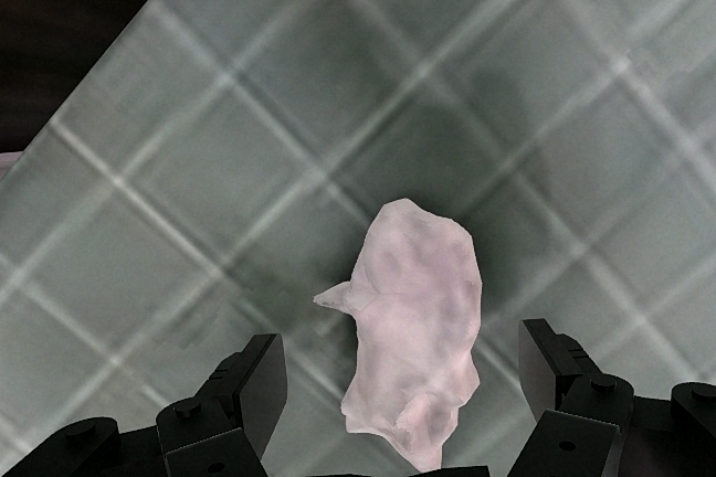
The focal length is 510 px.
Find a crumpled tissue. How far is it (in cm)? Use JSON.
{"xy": [416, 364], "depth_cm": 14.7}
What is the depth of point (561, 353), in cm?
12.4
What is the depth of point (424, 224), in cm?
14.4
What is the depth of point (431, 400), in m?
0.156
